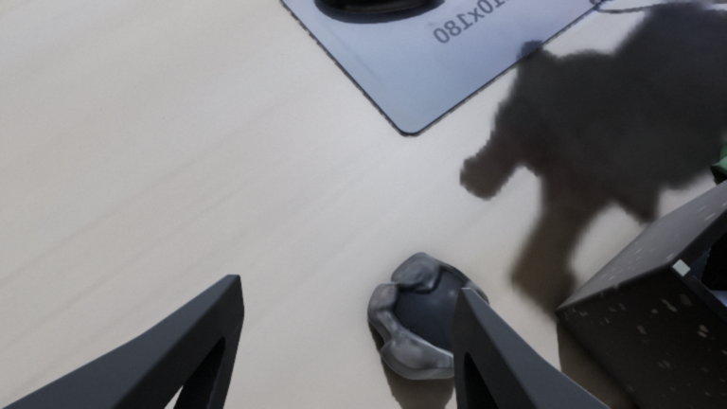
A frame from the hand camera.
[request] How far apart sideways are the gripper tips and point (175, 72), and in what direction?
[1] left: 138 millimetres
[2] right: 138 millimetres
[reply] [1]
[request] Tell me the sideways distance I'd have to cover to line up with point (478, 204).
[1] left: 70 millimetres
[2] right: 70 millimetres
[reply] [2]
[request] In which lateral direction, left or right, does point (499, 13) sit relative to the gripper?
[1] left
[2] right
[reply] [2]
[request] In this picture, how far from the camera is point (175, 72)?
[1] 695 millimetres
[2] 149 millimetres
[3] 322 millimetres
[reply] [3]
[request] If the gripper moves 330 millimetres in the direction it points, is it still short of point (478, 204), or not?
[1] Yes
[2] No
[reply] [2]
